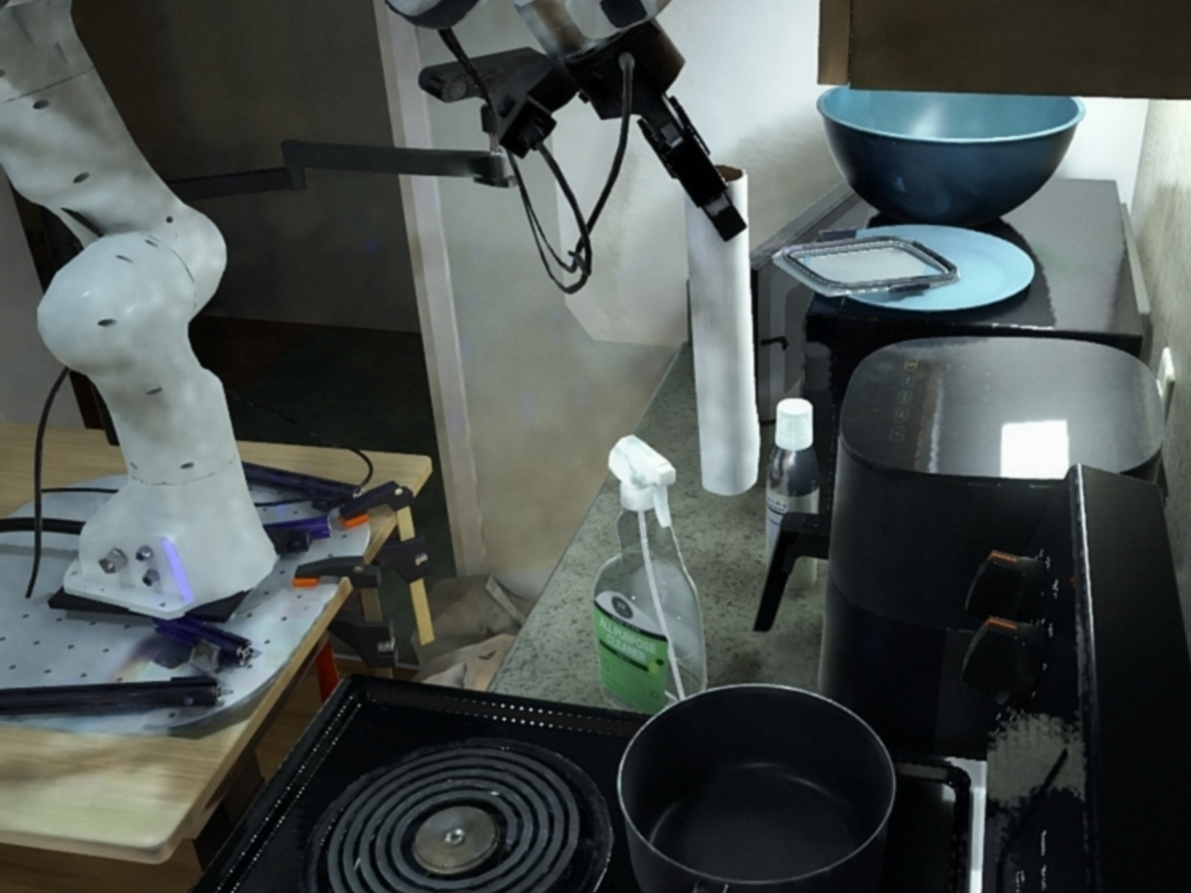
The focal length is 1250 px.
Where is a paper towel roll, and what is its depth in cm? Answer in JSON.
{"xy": [726, 473], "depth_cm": 108.4}
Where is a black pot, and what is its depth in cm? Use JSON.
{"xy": [764, 832], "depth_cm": 94.0}
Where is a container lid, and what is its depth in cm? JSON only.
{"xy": [878, 267], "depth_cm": 130.4}
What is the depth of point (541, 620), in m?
1.28
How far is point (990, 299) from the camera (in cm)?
122.3
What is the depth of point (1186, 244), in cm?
114.1
